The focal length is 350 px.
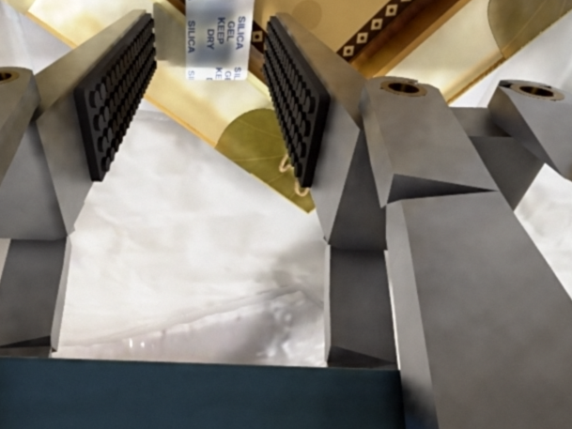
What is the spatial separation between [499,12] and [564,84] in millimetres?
96

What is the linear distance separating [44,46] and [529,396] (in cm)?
17.9

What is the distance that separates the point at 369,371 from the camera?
2.5 cm

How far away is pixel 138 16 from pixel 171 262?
0.561 ft

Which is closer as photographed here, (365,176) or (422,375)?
(422,375)

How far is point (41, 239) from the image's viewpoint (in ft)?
0.18

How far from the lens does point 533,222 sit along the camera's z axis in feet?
0.99

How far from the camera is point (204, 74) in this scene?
135 millimetres

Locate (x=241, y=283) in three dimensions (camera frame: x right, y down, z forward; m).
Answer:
(-0.038, 0.047, 0.266)

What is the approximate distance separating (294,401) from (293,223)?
0.718 ft

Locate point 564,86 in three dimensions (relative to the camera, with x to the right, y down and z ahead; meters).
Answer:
(0.147, -0.075, 0.228)

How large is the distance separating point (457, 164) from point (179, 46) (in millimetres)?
125

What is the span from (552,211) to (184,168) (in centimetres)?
26.2

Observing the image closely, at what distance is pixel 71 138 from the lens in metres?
0.05

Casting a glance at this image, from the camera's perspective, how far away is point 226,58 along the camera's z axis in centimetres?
13.2

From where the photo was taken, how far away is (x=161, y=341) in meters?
0.27

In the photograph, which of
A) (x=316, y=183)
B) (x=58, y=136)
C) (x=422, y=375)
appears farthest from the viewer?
(x=316, y=183)

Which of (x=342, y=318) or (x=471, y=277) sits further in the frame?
(x=342, y=318)

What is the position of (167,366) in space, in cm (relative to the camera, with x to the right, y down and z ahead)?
(-0.8, 0.9, 2.2)

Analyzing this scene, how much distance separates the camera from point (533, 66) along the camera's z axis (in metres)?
0.21

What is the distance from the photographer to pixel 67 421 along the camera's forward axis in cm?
1.9

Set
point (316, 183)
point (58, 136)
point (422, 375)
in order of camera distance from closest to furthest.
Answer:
1. point (422, 375)
2. point (58, 136)
3. point (316, 183)

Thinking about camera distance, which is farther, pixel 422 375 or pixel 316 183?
pixel 316 183
